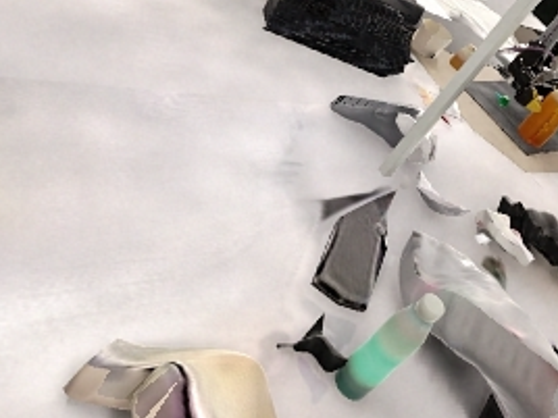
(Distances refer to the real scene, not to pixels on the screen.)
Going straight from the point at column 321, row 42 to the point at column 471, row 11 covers 1.7 meters.
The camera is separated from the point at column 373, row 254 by 1.1 meters.
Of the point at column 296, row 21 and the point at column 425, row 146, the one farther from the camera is the point at column 296, row 21.
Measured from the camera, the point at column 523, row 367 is 0.8 meters away.
